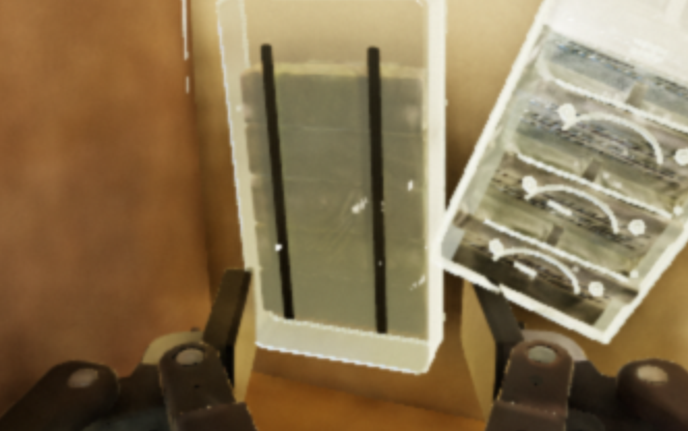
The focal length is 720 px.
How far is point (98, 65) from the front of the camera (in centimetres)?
14.1

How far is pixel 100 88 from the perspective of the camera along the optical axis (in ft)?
0.470

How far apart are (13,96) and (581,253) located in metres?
0.116

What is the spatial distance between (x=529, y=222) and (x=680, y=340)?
1.96 inches

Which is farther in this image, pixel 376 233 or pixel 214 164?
pixel 214 164

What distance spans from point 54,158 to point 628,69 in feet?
0.359

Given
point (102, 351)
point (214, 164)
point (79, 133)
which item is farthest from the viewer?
point (214, 164)

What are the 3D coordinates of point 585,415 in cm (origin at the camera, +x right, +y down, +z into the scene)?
(4.3, 3.6, 13.1)

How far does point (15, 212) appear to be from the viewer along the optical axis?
125mm

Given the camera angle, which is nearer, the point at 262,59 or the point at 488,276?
the point at 262,59

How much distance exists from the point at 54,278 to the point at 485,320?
88mm

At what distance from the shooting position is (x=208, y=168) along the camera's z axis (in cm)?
19.5

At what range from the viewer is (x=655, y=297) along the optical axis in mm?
171

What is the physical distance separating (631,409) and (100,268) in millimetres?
109

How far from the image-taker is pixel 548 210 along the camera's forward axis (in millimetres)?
156

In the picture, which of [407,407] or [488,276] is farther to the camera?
[407,407]

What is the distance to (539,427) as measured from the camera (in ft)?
0.366

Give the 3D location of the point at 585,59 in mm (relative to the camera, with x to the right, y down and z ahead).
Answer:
(47, -30, 138)

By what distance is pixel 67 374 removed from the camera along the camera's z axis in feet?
0.432

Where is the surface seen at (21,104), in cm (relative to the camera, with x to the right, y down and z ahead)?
(-5.5, -1.9, 12.0)

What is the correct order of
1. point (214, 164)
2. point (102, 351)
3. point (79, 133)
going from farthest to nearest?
point (214, 164), point (102, 351), point (79, 133)

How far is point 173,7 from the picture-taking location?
167 mm

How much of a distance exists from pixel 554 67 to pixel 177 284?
4.41 inches
